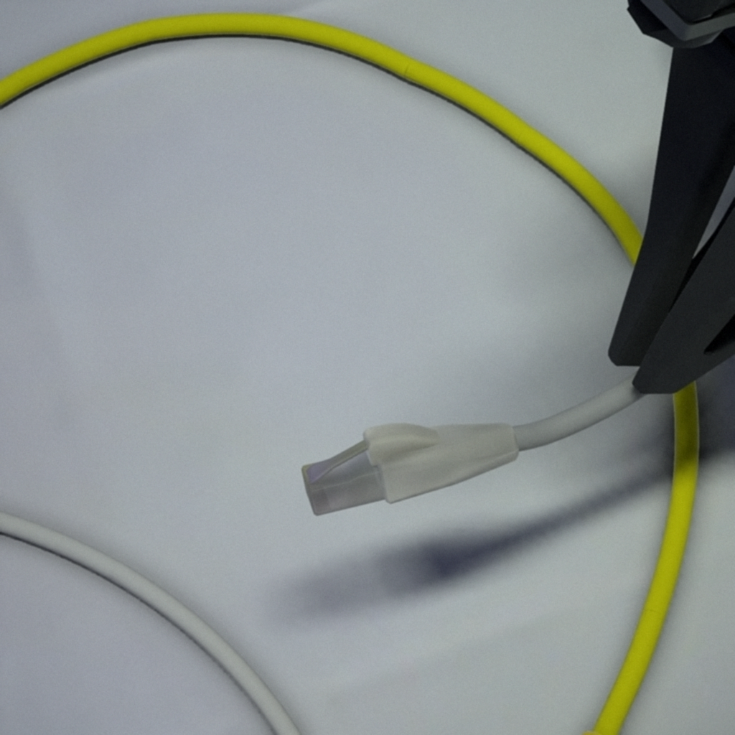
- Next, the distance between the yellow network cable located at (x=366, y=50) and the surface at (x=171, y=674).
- ~18.4 cm
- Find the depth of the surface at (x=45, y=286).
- ~58.2 cm
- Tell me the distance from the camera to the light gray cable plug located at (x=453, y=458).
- ~46.2 cm
